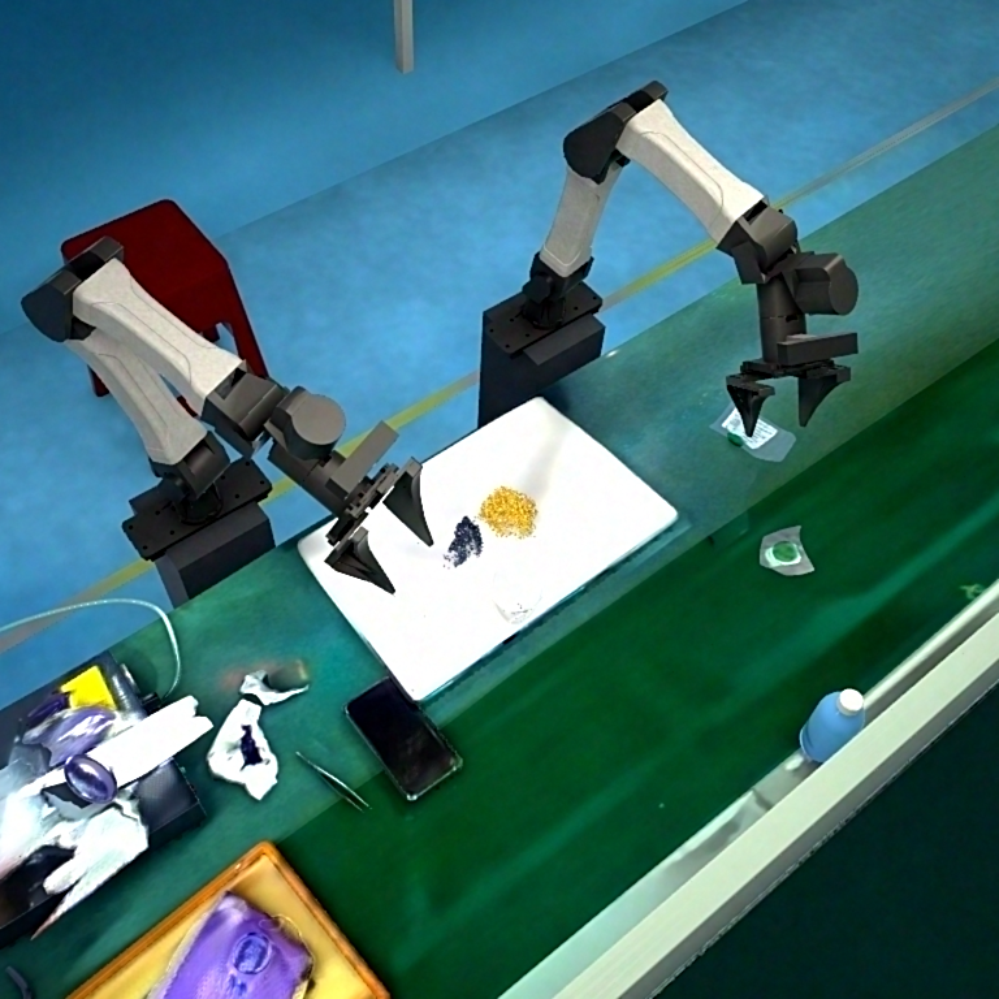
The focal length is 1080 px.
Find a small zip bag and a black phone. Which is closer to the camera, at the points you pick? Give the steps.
Small zip bag: pixel (778, 546), depth ≈ 149.1 cm
Black phone: pixel (375, 709), depth ≈ 131.8 cm
Depths: 131.8 < 149.1
Closer: black phone
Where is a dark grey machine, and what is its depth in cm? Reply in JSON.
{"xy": [115, 680], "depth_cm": 127.9}
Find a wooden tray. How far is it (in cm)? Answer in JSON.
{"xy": [263, 870], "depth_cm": 120.2}
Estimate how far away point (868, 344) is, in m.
1.723
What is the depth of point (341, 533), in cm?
121.4
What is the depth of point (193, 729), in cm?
124.6
